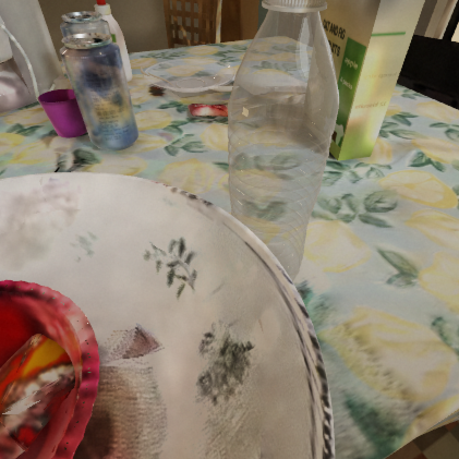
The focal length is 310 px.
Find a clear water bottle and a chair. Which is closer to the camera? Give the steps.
Clear water bottle: at (287, 127), depth ≈ 15.6 cm
Chair: at (216, 4), depth ≈ 156.4 cm
Comparison: 15.6 < 156.4
Answer: clear water bottle
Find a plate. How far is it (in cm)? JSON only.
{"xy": [212, 74], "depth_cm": 60.9}
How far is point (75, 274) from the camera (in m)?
0.253
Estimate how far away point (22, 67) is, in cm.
49.5
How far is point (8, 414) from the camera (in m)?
0.173
